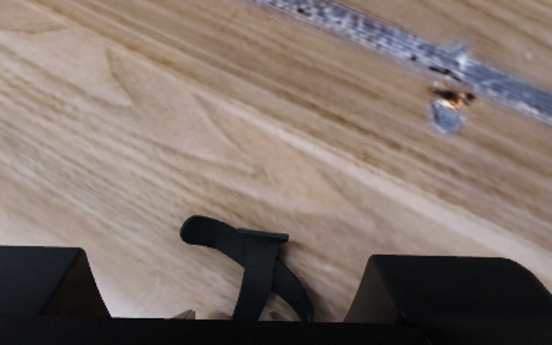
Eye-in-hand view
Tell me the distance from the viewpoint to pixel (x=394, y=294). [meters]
It's about 0.047 meters away.
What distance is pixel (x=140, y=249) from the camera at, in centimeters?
Roughly 17.6 centimeters.
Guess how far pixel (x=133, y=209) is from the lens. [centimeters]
Around 18.2 centimeters.
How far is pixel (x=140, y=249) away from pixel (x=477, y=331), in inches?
I'd say 6.1 inches.
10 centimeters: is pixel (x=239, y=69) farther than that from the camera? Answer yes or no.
yes
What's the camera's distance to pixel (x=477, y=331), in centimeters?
It's roughly 4.6 centimeters from the lens.
